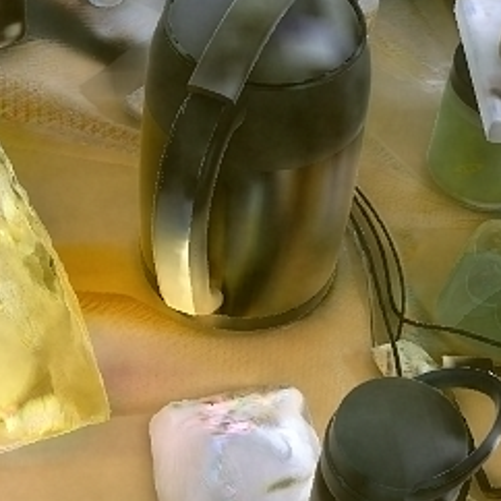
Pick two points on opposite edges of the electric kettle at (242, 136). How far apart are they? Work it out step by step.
True size ≈ 14.7 cm
Endpoints: (140, 129), (361, 146)
Size in the image = sqrt((361 - 140)^2 + (146 - 129)^2) = 222 px
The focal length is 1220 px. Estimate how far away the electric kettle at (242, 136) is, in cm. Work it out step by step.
Depth = focal length * true size / size in the image = 1220 * 14.7 / 222 = 80.8 cm
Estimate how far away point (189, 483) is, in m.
0.757
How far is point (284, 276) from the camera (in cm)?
85.2
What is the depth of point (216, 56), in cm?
72.2
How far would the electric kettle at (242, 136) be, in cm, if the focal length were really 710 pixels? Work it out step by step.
Depth = focal length * true size / size in the image = 710 * 14.7 / 222 = 47.0 cm
